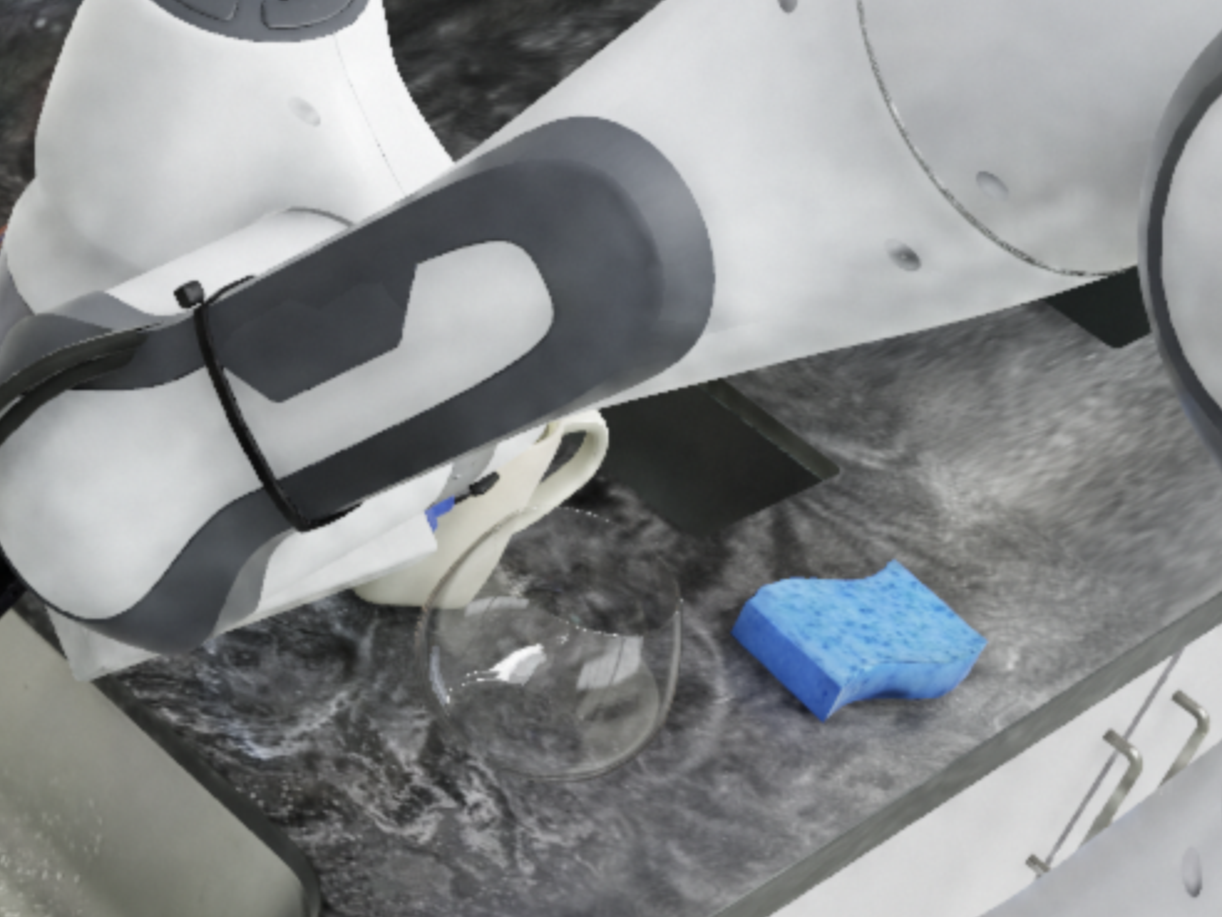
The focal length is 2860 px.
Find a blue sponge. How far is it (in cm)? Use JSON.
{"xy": [902, 622], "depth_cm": 143.4}
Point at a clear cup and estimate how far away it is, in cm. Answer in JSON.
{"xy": [525, 659], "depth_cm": 122.0}
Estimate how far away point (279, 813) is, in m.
1.213
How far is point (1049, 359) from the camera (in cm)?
176.2
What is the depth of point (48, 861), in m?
1.313
